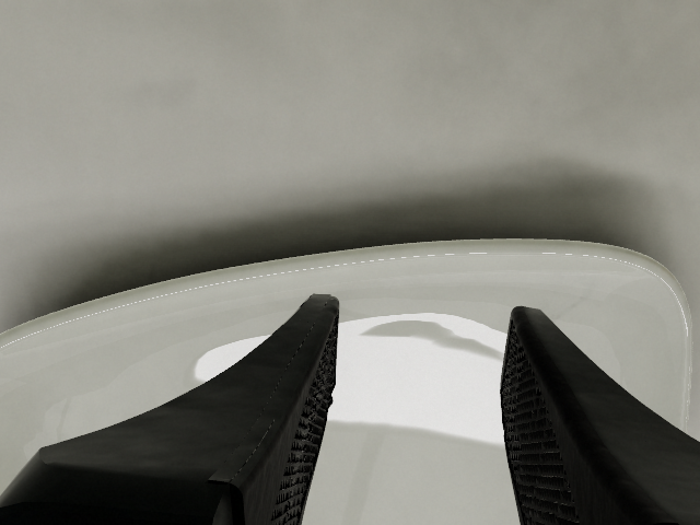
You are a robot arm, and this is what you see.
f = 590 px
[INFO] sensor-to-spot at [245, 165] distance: 0.180m
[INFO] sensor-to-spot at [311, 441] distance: 0.104m
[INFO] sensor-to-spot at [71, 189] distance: 0.181m
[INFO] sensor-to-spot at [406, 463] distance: 0.214m
